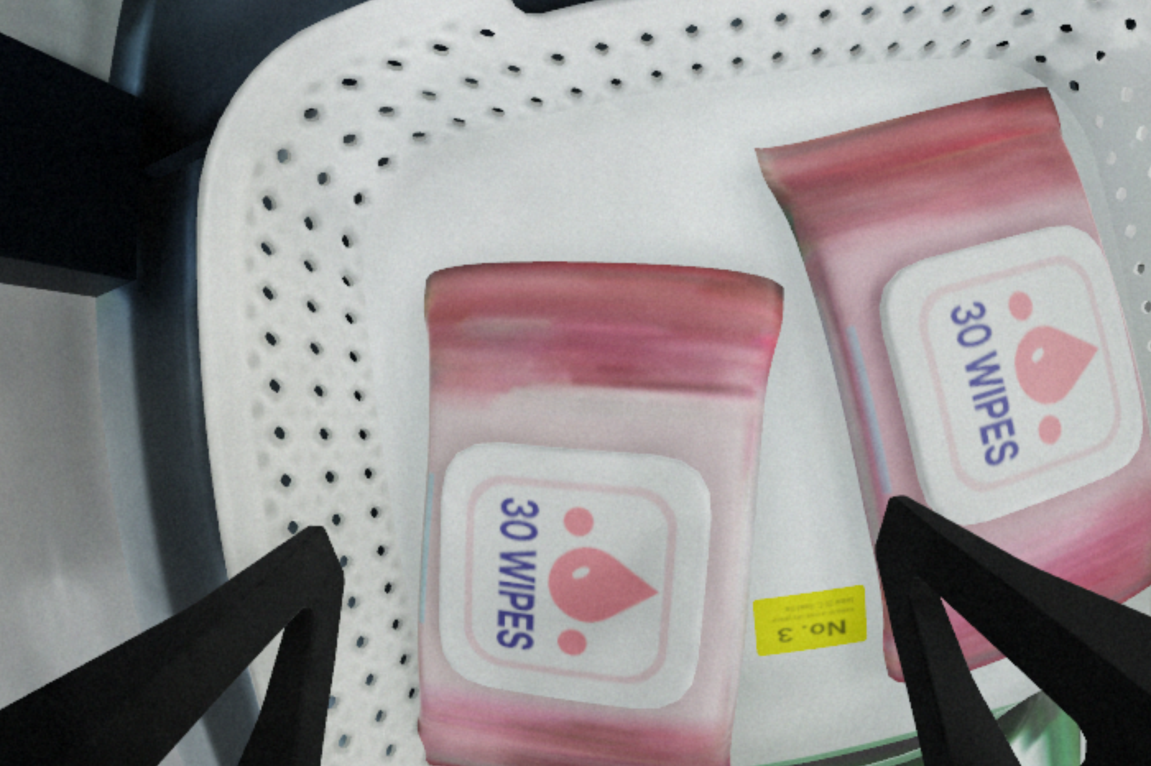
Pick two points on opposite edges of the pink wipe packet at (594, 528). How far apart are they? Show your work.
Real size ≈ 8.8 cm
Opposite edges: (422, 523), (754, 534)
Apparent size = √((754 − 422)² + (534 − 523)²) = 332 px
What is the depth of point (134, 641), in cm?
6.3
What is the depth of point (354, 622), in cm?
16.5
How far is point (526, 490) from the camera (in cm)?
16.0
